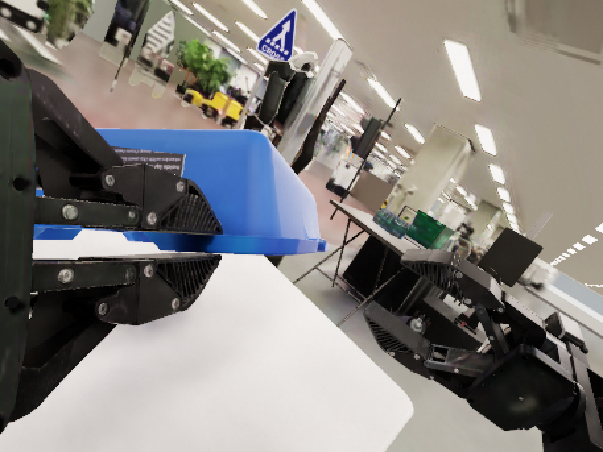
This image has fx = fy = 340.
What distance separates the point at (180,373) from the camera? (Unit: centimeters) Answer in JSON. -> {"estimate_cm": 35.7}
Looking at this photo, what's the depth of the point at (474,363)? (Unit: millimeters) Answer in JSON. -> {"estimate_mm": 292}
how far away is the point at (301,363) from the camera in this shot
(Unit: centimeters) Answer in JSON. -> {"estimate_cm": 48.1}
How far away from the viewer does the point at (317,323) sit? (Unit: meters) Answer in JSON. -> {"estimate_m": 0.616}
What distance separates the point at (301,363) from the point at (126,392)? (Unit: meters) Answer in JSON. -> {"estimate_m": 0.240}
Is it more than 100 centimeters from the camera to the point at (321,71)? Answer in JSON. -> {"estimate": true}
